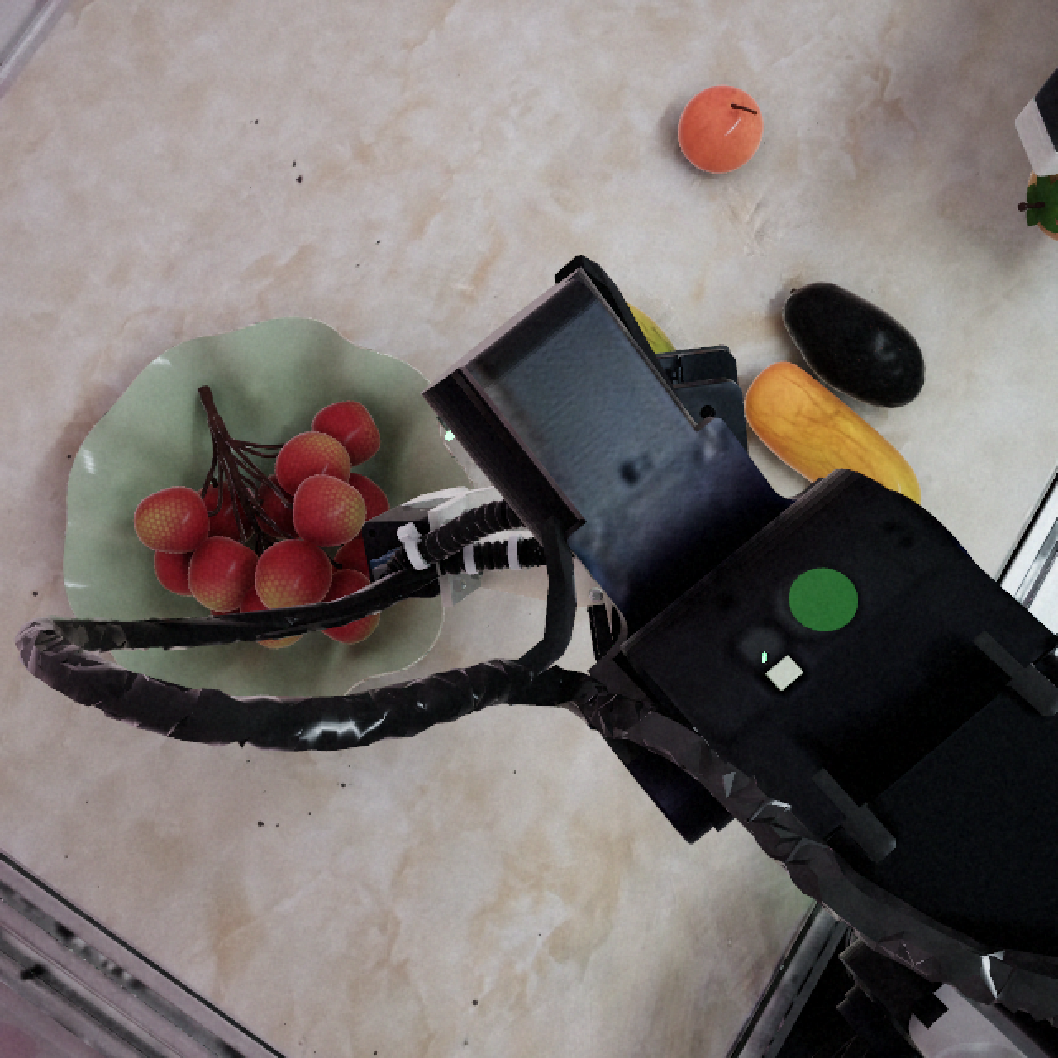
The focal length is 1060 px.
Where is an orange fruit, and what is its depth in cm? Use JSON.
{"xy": [723, 136], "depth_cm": 62.7}
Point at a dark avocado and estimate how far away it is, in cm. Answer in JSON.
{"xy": [840, 343], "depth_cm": 59.3}
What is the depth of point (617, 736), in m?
0.235
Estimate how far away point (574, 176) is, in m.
0.670
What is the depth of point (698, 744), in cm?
22.0
